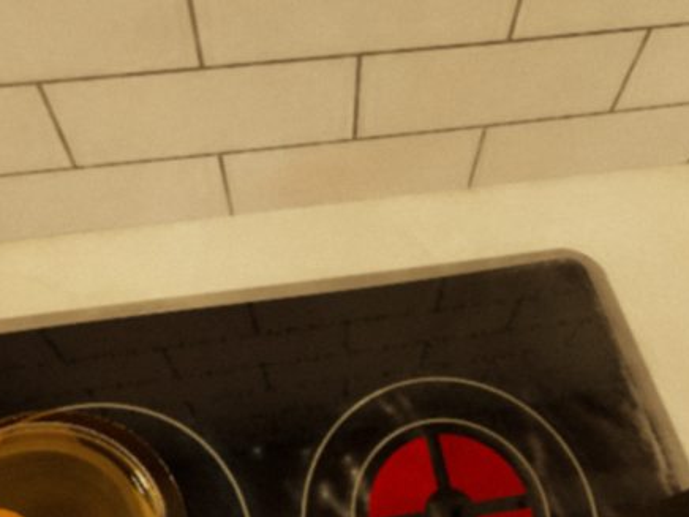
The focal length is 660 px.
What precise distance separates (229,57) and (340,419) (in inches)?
4.70

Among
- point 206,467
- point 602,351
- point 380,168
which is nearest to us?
point 206,467

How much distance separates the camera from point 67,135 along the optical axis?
0.721ft

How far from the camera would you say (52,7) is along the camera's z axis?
18.3 cm

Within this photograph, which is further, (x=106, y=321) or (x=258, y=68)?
(x=106, y=321)

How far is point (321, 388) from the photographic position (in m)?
0.221

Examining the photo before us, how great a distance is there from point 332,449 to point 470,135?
0.416 feet

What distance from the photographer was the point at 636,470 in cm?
20.6

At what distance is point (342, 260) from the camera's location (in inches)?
10.06

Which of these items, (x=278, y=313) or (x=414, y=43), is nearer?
(x=414, y=43)

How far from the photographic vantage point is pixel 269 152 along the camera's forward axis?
0.241m

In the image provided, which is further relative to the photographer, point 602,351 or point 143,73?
point 602,351

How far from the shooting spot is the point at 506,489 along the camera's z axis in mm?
202

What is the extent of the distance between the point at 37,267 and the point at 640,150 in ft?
0.807

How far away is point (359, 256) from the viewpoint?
25.7cm

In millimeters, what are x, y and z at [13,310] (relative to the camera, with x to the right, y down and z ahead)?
(-120, 19, 240)

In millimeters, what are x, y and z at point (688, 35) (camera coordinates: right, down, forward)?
(118, -76, 228)

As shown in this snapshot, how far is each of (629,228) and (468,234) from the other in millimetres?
66

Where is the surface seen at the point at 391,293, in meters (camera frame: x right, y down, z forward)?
(0.017, 0.013, 0.242)

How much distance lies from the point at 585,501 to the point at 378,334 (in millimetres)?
86

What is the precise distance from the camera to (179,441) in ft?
0.686

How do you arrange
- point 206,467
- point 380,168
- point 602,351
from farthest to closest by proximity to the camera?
point 380,168, point 602,351, point 206,467

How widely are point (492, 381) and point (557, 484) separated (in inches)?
1.52
